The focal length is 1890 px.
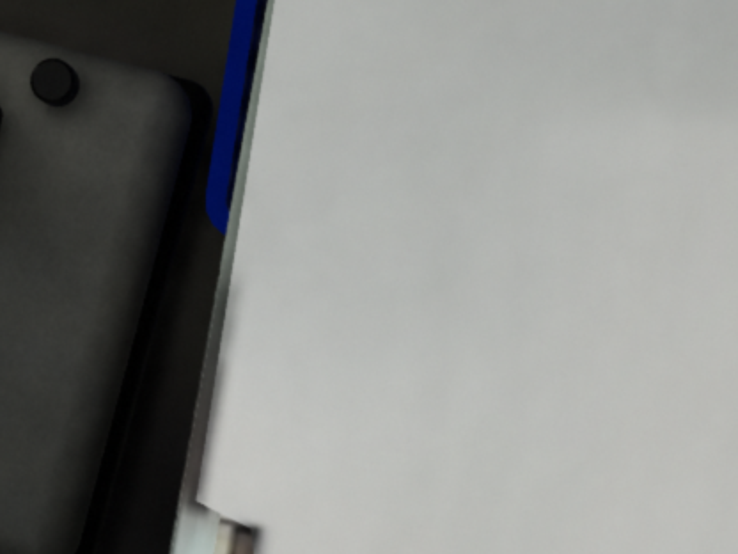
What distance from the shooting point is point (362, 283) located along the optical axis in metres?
1.082

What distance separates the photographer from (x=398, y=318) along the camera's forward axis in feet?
3.549

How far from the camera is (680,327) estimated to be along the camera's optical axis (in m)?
1.083

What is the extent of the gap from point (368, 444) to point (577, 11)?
0.271 meters

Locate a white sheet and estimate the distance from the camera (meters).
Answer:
[573, 176], 1.085 meters

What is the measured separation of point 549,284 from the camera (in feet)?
3.553

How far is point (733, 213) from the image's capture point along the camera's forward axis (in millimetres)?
1085

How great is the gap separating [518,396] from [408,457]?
0.071 metres

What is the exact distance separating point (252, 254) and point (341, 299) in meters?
0.057

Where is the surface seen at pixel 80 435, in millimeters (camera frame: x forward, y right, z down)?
(1684, -259, 143)

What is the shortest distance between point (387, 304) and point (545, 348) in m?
0.092

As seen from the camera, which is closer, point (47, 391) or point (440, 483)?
point (440, 483)

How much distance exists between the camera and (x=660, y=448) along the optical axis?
1080 mm

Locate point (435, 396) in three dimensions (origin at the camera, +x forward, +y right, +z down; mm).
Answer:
(1081, 38, 68)

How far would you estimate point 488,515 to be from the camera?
1.079m

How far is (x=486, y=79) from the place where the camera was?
3.564ft
